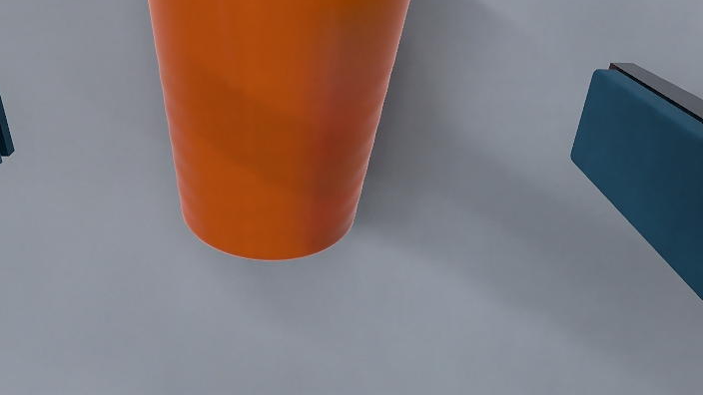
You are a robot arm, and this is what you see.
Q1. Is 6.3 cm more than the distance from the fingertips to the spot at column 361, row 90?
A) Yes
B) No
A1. A

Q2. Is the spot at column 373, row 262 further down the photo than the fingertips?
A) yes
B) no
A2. A

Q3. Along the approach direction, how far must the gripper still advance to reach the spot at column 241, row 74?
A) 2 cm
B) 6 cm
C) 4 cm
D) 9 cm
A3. C

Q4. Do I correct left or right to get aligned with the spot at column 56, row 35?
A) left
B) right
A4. A

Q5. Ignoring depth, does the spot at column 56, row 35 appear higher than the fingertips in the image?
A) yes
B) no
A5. A

